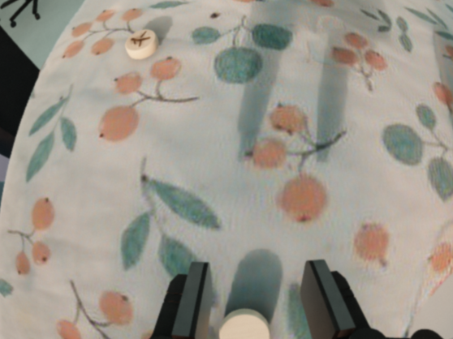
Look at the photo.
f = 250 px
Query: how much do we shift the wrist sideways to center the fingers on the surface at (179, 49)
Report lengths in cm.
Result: I'd say 5.2 cm to the left.
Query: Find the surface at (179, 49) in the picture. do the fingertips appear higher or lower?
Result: The fingertips are lower in the picture.
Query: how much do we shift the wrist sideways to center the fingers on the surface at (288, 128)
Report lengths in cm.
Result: I'd say 2.2 cm to the right.
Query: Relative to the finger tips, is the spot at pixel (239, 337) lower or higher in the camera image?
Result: In the camera image, the spot at pixel (239, 337) appears lower than the finger tips.
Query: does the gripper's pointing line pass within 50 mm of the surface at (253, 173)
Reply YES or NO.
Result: YES
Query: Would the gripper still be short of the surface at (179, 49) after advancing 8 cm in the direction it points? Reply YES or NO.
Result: YES
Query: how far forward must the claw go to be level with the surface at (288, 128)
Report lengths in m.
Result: Estimated 0.075 m.
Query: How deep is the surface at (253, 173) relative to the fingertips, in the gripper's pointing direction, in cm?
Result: 5.8 cm in the pointing direction.
